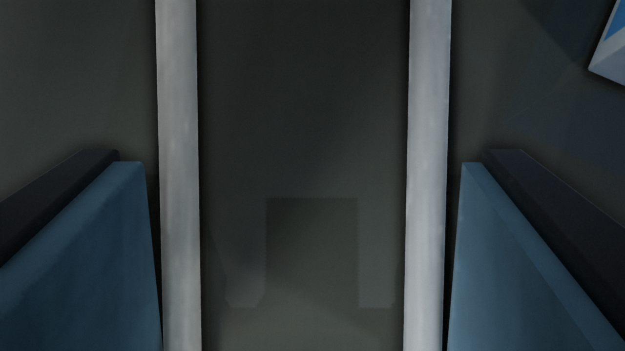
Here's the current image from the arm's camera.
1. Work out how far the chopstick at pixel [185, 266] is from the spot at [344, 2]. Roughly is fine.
4 centimetres.
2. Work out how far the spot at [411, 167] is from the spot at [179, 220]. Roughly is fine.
3 centimetres.
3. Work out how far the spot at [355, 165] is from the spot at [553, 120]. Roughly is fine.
3 centimetres.
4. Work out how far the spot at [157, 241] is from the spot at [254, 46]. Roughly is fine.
3 centimetres.
